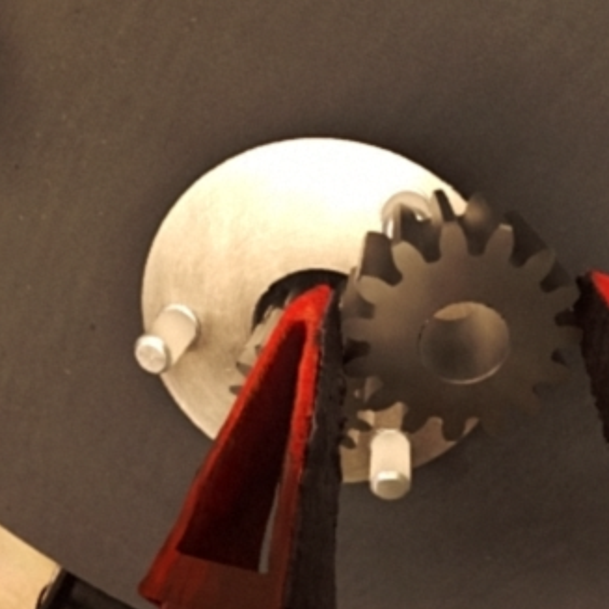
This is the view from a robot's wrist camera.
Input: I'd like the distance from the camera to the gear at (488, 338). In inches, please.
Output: Around 3.8 in
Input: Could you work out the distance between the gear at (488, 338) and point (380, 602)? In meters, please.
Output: Around 0.225 m
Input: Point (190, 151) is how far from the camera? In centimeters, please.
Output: Around 17.8 cm
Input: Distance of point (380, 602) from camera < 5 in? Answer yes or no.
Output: No
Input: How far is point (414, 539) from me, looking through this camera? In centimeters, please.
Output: Around 23.3 cm
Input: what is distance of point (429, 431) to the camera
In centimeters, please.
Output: Around 19.7 cm
